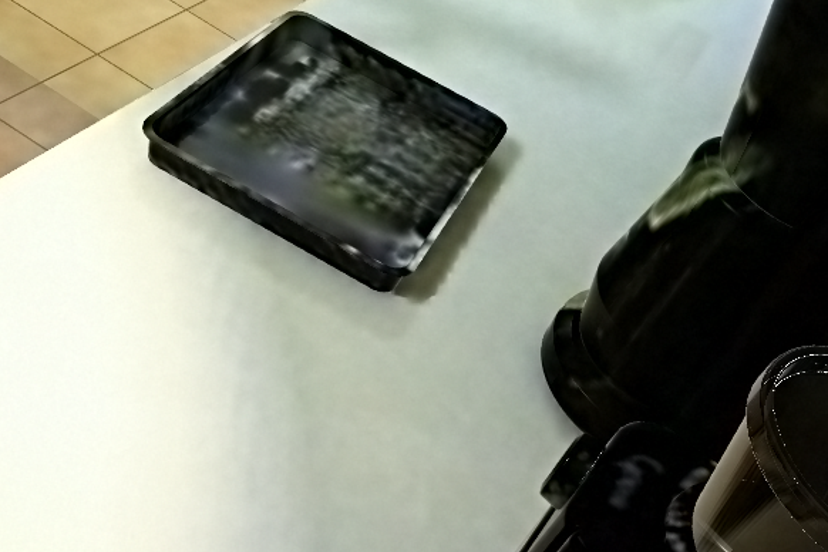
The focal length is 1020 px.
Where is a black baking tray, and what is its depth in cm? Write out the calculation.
Pixel: (323, 179)
Opposite edges: (206, 72), (453, 212)
Size in the image = √((453 − 206)² + (212 − 72)²) = 284 px
Actual size ≈ 24.8 cm
Depth = focal length × actual size / size in the image = 1020 × 24.8 / 284 = 89.1 cm
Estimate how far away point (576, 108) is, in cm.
111.7
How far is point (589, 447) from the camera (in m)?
0.512
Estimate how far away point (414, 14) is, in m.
1.148
